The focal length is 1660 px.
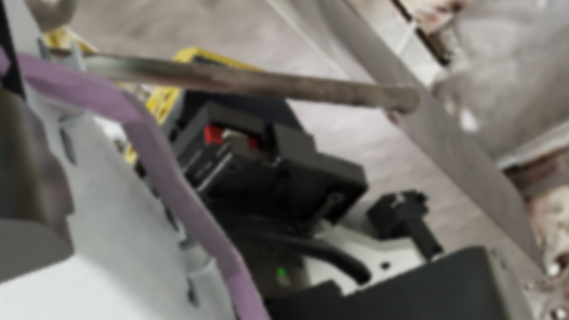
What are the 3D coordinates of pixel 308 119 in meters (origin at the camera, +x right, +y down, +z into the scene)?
(0.014, -0.023, 0.949)

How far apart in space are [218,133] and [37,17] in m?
0.075

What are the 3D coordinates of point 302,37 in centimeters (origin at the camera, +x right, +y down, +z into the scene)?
(0.9, -6.4, 85.9)

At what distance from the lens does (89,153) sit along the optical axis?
13.73 inches

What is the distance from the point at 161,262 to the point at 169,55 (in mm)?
458

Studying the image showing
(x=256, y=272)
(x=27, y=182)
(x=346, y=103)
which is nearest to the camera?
(x=27, y=182)

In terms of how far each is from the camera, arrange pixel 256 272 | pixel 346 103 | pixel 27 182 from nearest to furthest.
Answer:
1. pixel 27 182
2. pixel 256 272
3. pixel 346 103

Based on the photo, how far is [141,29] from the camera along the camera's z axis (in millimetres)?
811

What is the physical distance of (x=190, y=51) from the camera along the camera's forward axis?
65.5cm

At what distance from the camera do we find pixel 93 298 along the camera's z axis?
36.4cm

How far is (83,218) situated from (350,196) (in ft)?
0.954

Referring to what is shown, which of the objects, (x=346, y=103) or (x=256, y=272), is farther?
(x=346, y=103)

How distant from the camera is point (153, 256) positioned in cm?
38.6

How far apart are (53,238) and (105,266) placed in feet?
0.232

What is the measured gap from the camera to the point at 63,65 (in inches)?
12.78

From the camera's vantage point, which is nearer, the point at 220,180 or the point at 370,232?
the point at 220,180

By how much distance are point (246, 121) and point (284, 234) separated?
2.67 inches

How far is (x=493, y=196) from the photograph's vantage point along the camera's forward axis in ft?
3.955

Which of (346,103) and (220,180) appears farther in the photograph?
(346,103)

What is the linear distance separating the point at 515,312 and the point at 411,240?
12.6 cm

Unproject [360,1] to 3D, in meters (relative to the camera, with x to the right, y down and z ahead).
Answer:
(0.067, -0.139, 1.448)

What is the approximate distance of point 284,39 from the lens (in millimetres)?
856

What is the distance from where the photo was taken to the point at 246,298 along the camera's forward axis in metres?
0.435
